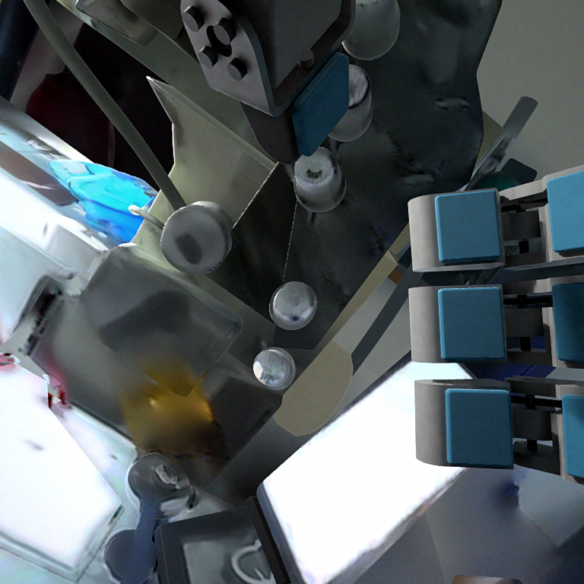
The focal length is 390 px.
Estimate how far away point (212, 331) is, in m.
0.245
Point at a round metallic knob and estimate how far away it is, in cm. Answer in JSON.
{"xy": [267, 364], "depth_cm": 22.7}
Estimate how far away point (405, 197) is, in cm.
21.6
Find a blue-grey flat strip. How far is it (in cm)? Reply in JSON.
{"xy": [130, 549], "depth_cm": 22.7}
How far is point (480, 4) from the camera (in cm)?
18.6
